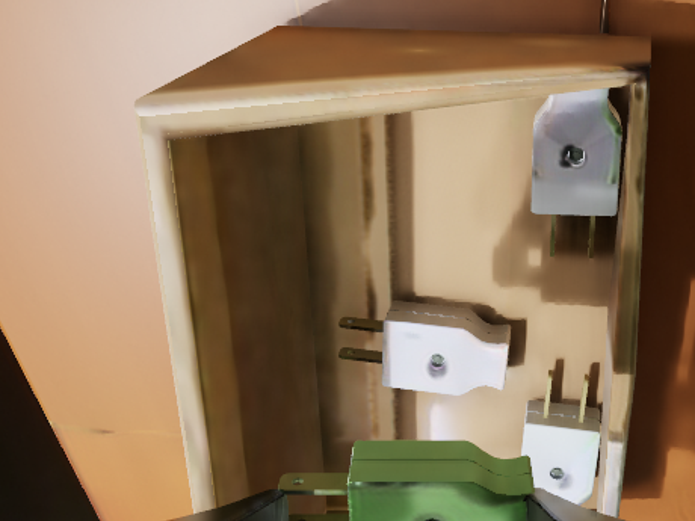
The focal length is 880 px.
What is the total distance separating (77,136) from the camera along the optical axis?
0.339m

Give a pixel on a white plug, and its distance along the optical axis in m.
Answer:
[505,328], 0.307 m

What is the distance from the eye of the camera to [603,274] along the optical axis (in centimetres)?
29.5

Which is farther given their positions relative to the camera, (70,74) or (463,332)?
(70,74)

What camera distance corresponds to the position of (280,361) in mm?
293

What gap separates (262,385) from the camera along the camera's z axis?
0.276 meters

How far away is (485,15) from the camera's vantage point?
0.285 meters

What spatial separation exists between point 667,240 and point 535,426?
0.264ft

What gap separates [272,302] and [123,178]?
0.315 ft

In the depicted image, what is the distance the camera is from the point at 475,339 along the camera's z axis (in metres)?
0.299

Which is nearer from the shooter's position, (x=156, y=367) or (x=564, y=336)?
(x=564, y=336)

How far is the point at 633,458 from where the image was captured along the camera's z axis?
13.30 inches

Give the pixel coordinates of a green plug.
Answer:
[467, 499]

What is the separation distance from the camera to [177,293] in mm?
218

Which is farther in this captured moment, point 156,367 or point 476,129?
point 156,367

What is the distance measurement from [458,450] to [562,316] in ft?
0.359

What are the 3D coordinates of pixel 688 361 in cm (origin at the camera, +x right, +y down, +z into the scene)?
(12.6, 3.8, 31.6)

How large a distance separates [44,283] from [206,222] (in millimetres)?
169

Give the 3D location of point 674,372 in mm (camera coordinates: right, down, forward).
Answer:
(122, 42, 319)
